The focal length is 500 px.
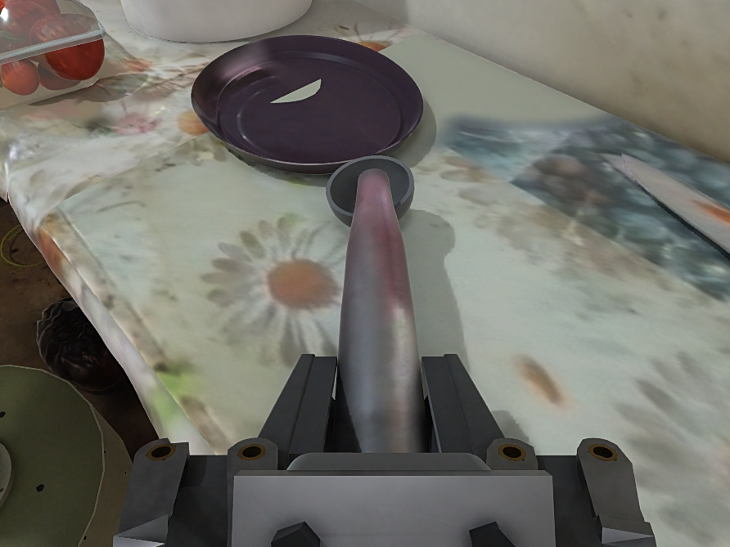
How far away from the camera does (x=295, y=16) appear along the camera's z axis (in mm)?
452

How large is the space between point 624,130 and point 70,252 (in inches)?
13.11

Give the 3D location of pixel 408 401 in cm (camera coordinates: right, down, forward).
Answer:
(1.3, 3.8, 15.0)

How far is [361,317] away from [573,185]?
7.12 inches

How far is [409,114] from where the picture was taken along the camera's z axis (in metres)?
0.332

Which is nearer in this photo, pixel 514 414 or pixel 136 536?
pixel 136 536

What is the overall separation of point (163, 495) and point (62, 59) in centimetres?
34.5

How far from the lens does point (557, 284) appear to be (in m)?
0.236

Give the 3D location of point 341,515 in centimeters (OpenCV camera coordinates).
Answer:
(-0.2, 2.0, 4.2)

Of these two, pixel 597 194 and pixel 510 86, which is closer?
pixel 597 194

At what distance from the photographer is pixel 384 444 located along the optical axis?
0.140 m

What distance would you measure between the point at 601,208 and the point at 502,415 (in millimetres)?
142

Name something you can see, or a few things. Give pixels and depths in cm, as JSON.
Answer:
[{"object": "strawberry", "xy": [83, 57], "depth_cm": 34.5}, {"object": "ice cream scoop", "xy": [371, 400], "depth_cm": 14.8}, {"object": "dark purple disc", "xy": [368, 90], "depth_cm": 36.0}, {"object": "knife", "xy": [709, 212], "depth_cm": 26.4}]

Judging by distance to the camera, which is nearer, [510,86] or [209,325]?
[209,325]

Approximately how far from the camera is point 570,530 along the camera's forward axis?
0.108 metres

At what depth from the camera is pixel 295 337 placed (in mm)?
219

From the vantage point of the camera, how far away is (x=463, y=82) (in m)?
0.368

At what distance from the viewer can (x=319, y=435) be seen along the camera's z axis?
126 millimetres
